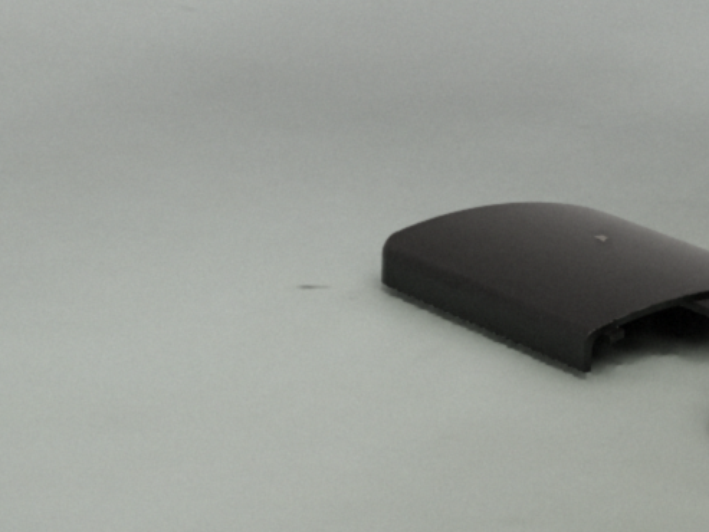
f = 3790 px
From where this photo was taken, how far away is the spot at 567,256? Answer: Approx. 19.9 inches.
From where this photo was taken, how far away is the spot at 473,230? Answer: Approx. 20.5 inches.
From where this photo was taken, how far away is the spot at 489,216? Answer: Approx. 20.7 inches.
